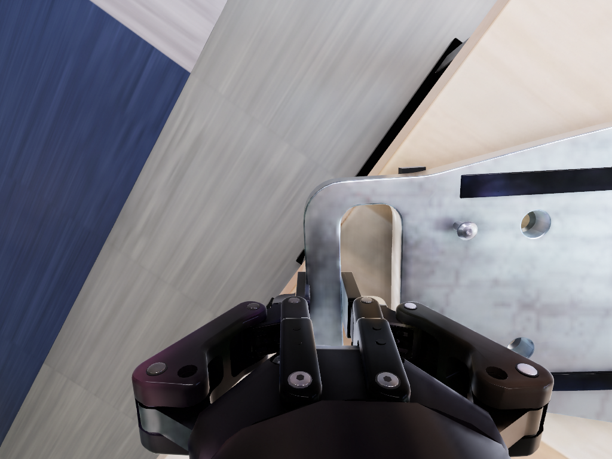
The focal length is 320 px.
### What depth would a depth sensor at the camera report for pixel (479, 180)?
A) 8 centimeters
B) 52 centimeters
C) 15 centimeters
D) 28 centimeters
C)

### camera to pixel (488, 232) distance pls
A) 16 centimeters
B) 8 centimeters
A)

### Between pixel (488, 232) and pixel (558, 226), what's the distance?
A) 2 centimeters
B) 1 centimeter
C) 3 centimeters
C)

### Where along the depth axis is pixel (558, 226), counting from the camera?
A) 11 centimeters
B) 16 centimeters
B)

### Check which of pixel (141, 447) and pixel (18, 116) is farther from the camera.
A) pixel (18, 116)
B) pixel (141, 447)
B)

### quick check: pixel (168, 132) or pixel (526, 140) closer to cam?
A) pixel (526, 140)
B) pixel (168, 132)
A)

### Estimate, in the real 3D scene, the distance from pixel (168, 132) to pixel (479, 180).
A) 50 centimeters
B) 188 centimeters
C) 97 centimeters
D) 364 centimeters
C)

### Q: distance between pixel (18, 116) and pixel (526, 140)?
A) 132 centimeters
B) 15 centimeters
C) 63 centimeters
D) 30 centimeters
A)

